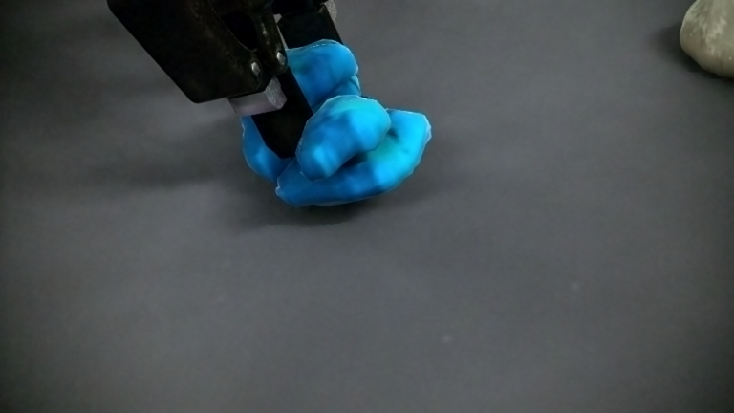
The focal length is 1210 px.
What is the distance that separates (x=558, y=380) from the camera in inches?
16.90

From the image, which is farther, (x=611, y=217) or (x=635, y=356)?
(x=611, y=217)

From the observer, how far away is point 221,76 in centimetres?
42.5

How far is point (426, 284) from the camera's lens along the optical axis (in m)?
0.47

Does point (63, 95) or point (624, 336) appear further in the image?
point (63, 95)

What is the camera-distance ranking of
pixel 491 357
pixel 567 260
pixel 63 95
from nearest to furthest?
pixel 491 357
pixel 567 260
pixel 63 95

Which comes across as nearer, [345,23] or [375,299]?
[375,299]

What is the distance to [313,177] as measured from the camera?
17.67 inches

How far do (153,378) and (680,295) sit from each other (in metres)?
0.20

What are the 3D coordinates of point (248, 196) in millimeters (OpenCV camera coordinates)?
(-49, -4, 502)

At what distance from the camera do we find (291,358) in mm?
433

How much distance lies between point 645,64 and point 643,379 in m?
0.21

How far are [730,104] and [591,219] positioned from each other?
0.379 feet

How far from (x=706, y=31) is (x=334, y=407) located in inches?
10.90

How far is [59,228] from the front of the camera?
482 mm

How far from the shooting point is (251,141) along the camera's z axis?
48.5 cm

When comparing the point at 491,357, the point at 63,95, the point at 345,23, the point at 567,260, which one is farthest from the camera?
the point at 345,23

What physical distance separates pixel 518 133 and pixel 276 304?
0.15 meters

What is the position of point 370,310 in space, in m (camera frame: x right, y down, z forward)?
(0.001, 0.039, 0.453)

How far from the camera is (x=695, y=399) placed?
42.5cm

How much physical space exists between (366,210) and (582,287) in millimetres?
93

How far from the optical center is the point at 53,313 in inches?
17.58

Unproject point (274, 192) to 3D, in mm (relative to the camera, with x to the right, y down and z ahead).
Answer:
(-38, -6, 504)
